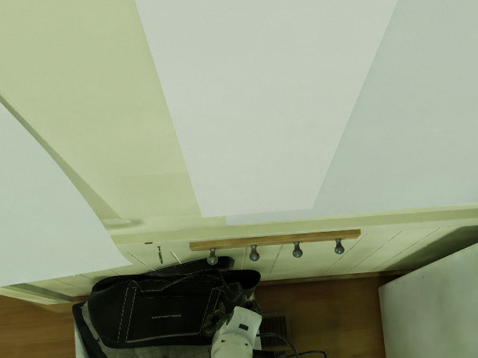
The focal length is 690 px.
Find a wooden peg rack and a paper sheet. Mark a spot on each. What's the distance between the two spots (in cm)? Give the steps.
Wooden peg rack: at (272, 241), depth ≈ 128.0 cm
Paper sheet: at (284, 27), depth ≈ 47.3 cm
Offset across the image ≈ 25.1 cm
Depth offset = 128.0 - 47.3 = 80.7 cm
Distance = √(offset across the image² + depth offset²) = √(25.1² + 80.7²) = 84.5 cm
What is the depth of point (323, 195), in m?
1.014
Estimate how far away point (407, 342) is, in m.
2.006
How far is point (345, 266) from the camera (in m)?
2.166
